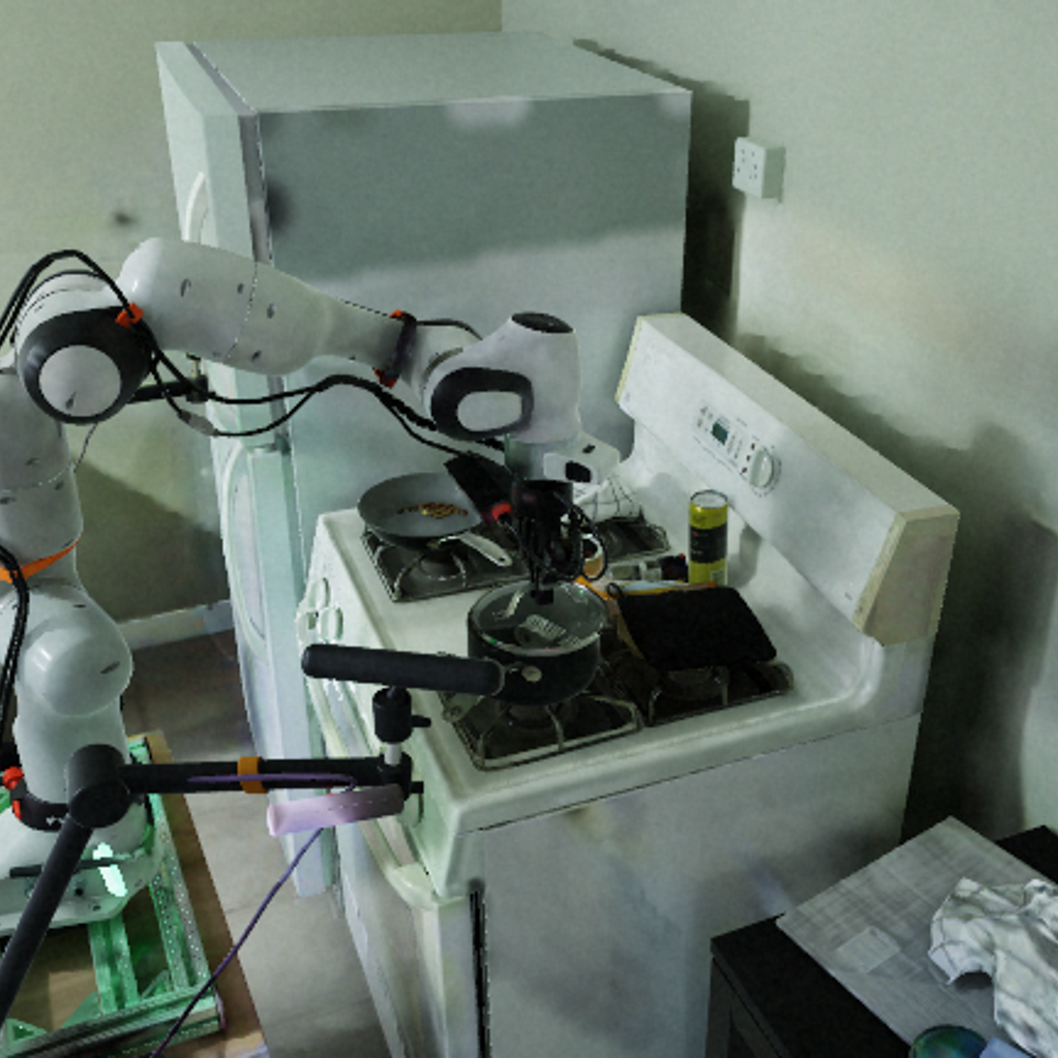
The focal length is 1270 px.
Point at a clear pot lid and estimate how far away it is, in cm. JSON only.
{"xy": [540, 637], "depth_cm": 150.1}
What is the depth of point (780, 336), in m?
2.098
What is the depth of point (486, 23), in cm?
299.4
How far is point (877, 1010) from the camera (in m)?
1.401
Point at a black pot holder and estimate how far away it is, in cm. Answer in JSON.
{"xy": [689, 640], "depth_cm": 165.2}
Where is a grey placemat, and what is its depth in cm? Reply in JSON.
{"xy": [858, 922], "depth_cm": 151.4}
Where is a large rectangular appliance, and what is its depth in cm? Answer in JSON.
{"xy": [189, 84], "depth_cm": 192.6}
